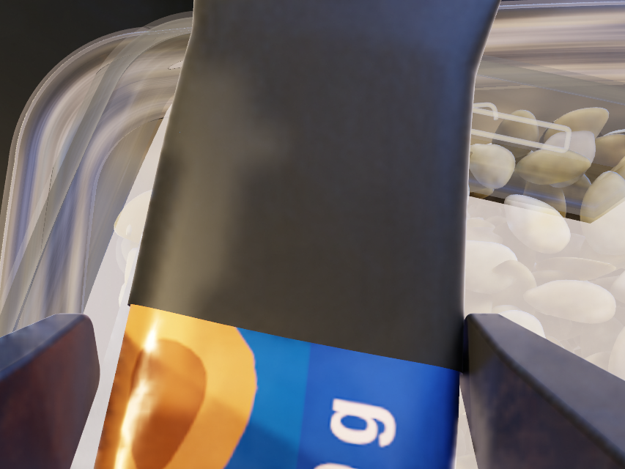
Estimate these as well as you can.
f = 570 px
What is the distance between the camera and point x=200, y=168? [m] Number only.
0.073
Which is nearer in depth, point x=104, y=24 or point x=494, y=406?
point x=494, y=406
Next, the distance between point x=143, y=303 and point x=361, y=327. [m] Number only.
0.027
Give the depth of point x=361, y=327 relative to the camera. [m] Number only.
0.068
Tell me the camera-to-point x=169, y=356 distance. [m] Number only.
0.068
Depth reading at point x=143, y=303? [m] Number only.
0.071
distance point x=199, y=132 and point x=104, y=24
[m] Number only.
0.151
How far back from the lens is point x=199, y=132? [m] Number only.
0.075
